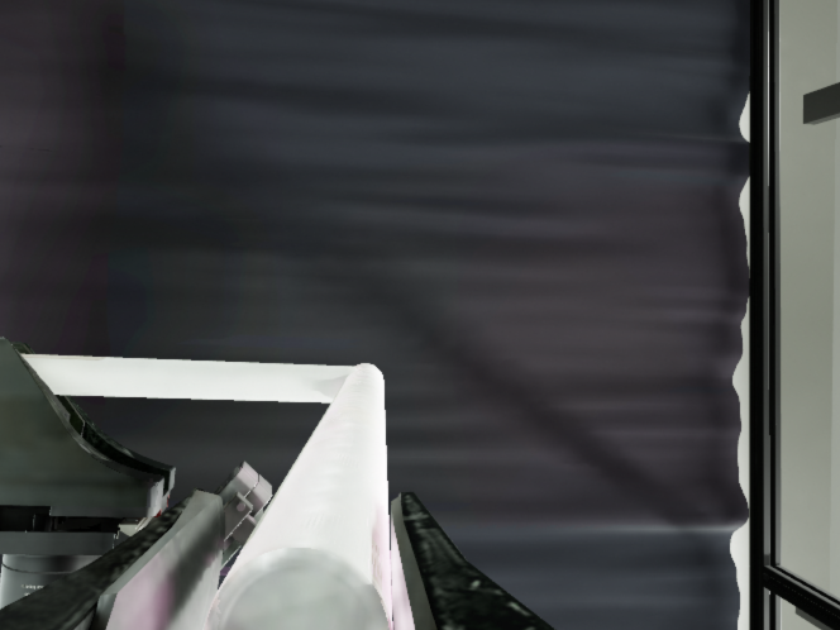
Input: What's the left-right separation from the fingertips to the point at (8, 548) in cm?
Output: left 15.7
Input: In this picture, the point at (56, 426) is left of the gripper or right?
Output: left
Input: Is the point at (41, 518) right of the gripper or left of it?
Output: left
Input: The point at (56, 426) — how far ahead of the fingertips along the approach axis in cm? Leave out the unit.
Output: 15.2
